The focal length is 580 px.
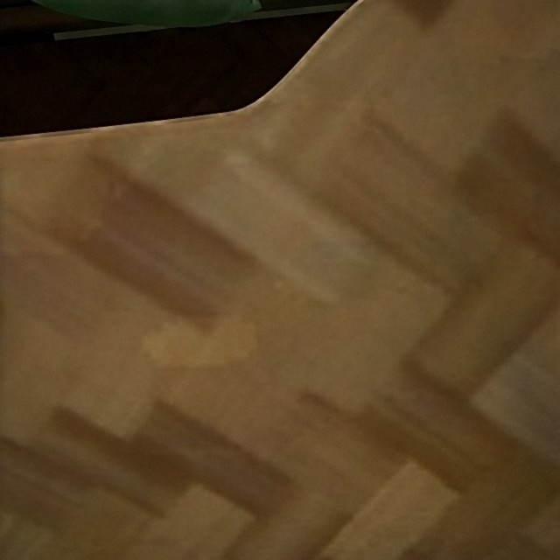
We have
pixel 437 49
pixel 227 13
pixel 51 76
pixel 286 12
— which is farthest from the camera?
pixel 286 12

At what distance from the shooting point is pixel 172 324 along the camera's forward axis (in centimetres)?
12.4

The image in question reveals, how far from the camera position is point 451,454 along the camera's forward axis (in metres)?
0.139

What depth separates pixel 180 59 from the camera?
16.33 inches

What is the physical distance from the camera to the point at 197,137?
0.108m

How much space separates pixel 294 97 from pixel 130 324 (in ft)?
0.189

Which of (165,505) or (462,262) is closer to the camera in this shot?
(462,262)

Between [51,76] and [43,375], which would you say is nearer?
[43,375]

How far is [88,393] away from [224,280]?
1.64 inches

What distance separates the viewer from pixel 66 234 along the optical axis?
0.378ft

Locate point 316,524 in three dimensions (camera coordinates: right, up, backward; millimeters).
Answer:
(9, -62, -147)

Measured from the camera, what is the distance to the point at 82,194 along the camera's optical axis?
112 mm

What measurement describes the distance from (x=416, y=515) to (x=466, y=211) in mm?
79

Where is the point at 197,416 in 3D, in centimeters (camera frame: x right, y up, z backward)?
(-1.9, -3.1, -13.4)

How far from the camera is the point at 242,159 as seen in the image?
110mm

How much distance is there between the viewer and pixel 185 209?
0.114 meters

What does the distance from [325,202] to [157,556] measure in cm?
10.3

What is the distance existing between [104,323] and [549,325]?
3.77 inches

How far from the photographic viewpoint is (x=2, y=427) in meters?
0.134

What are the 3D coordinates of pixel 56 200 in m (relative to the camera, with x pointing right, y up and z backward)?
(-0.043, 0.015, -0.113)

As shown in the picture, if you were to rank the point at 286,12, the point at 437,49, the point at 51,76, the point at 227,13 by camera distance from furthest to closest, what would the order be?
1. the point at 286,12
2. the point at 51,76
3. the point at 227,13
4. the point at 437,49

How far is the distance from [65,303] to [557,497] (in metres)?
0.127
